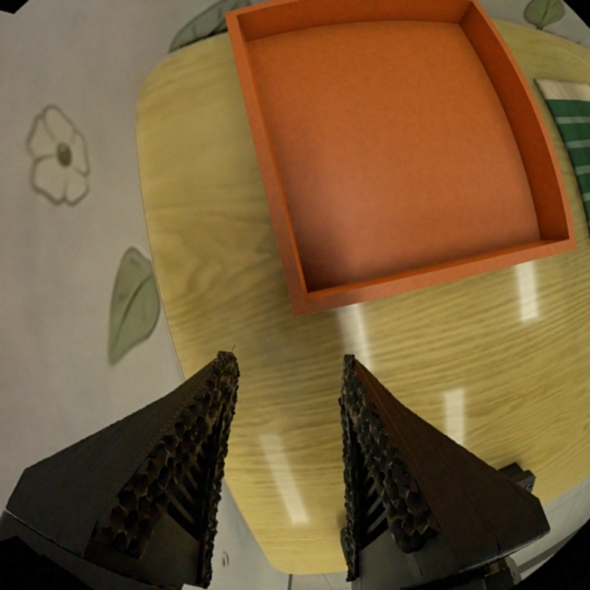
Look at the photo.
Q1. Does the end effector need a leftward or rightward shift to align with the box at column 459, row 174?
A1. right

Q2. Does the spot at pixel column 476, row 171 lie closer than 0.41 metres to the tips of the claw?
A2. yes

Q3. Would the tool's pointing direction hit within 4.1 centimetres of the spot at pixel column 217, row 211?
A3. no

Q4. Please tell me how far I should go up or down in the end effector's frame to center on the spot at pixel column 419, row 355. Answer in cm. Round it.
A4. down 6

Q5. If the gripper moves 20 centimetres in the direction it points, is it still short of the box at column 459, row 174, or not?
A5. no

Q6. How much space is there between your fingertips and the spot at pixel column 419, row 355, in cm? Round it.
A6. 14

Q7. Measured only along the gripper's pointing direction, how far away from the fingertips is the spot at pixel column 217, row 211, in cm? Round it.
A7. 12

